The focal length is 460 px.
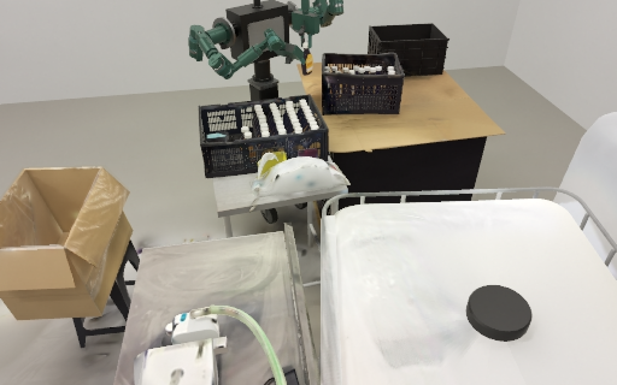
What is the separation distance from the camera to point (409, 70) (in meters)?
3.120

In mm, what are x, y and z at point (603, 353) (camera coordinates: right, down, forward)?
(759, 415, 1173)

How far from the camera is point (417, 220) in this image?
1.601 meters

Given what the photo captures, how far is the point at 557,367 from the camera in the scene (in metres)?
1.141

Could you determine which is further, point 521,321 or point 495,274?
point 495,274

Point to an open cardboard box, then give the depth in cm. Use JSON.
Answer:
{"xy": [83, 240], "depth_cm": 191.2}

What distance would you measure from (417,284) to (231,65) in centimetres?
138.0

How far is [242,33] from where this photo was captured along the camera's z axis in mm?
2530

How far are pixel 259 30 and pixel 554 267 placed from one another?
194.6 cm

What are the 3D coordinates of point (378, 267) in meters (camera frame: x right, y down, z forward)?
(0.220, 0.235, 1.422)

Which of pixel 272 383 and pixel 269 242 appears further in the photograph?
pixel 269 242

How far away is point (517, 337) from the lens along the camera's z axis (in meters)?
1.202

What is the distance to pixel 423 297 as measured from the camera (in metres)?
1.323

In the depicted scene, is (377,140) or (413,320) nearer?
(413,320)

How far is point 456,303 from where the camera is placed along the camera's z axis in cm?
130.5

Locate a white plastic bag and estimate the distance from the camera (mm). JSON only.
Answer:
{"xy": [309, 167], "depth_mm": 2092}

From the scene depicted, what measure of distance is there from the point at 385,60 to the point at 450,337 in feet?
6.675

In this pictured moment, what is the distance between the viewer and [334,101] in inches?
109.15

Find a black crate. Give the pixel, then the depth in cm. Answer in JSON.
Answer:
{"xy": [239, 165], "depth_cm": 225.7}

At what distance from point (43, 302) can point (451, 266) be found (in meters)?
1.729
